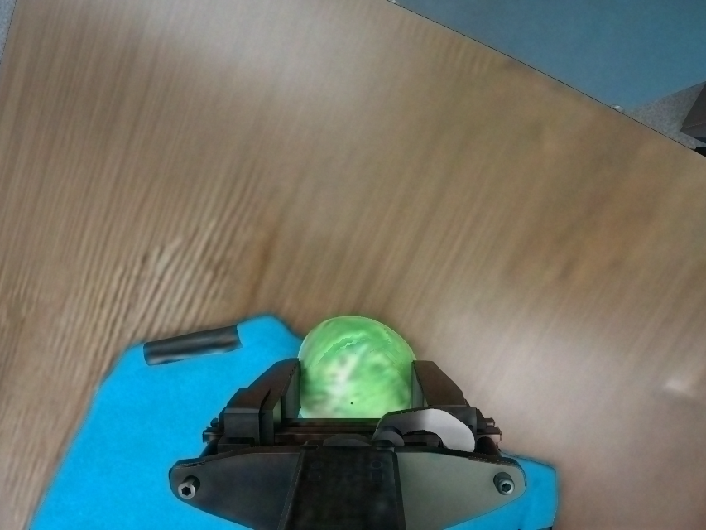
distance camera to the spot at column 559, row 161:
180 mm.
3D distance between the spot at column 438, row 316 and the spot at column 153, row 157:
169 mm.
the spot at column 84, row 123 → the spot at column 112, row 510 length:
221 mm.
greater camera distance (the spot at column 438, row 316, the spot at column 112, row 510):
The spot at column 112, row 510.
